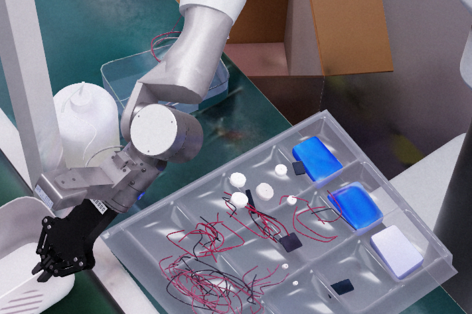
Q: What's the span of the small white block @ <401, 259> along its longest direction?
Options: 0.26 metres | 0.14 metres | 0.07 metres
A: 0.07 metres
